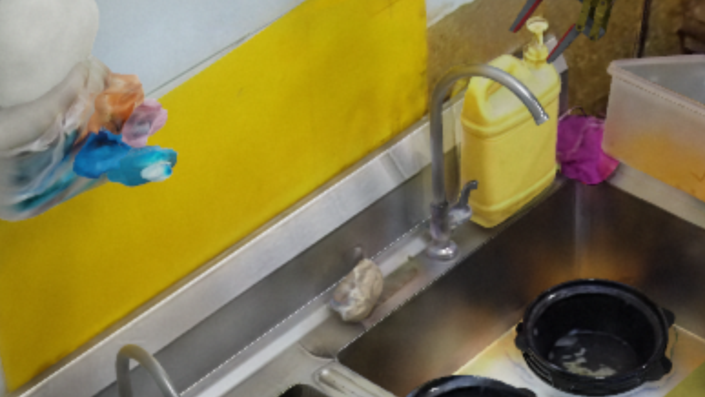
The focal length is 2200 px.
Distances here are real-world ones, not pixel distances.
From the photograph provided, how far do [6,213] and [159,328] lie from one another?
14.12 inches

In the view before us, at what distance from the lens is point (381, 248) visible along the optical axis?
2.85m

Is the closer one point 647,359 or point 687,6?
point 647,359

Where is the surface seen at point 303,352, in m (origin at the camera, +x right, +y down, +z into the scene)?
(-0.061, 0.190, 2.714)

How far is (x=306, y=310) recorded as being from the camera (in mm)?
2765

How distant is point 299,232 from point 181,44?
36.2cm

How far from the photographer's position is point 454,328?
2899 mm

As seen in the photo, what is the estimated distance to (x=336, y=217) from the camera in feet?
9.05

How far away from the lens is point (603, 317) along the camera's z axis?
303.6 cm

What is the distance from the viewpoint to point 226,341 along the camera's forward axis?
105.47 inches

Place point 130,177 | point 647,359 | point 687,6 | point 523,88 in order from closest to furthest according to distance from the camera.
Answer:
point 130,177, point 523,88, point 647,359, point 687,6

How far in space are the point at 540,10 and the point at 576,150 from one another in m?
0.20

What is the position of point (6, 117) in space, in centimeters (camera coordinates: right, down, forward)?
(-34.5, -8.1, 221.2)

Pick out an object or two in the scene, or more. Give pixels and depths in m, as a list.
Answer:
- tap spout (122, 379): 2.433 m

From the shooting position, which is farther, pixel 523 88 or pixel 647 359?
pixel 647 359

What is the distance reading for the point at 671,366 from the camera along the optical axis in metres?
2.93

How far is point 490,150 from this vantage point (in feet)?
9.22

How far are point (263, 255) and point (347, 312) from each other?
0.13 meters
